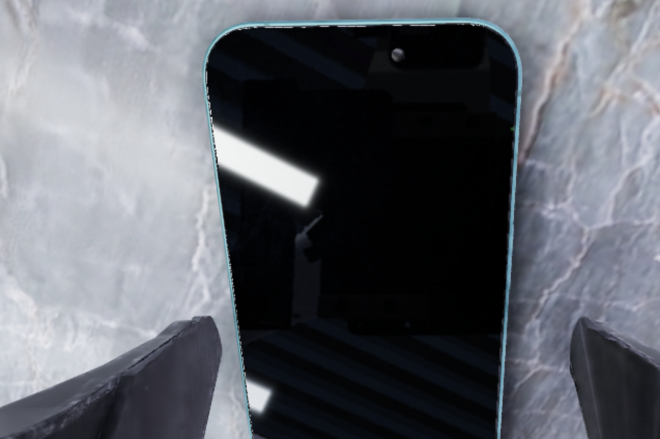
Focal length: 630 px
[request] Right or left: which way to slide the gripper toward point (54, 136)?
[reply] Left.
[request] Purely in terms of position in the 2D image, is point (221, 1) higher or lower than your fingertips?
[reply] Higher.
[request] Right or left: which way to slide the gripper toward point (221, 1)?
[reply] Left.
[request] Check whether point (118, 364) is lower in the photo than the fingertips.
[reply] Yes.
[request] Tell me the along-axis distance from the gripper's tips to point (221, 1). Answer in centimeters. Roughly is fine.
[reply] 6 cm.
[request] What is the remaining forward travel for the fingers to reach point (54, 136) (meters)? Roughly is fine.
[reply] 0.04 m.
